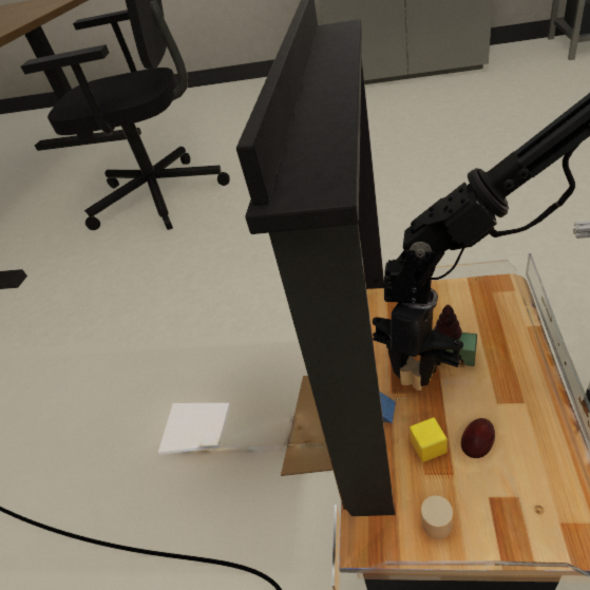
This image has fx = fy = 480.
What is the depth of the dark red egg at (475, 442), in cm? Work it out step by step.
Real size ~ 4.5 cm
Opposite edges: (469, 456), (487, 420)
Size in the image = sqrt((487 - 469)**2 + (456 - 420)**2) = 40 px
Depth = focal length * real size / size in the image = 480 * 4.5 / 40 = 54.0 cm
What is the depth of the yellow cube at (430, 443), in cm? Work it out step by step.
Real size ~ 4.0 cm
Opposite edges: (420, 422), (437, 456)
Size in the image = sqrt((437 - 420)**2 + (456 - 422)**2) = 38 px
Depth = focal length * real size / size in the image = 480 * 4.0 / 38 = 50.5 cm
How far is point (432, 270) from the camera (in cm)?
43.6
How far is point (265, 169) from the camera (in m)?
0.246
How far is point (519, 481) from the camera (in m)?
0.485
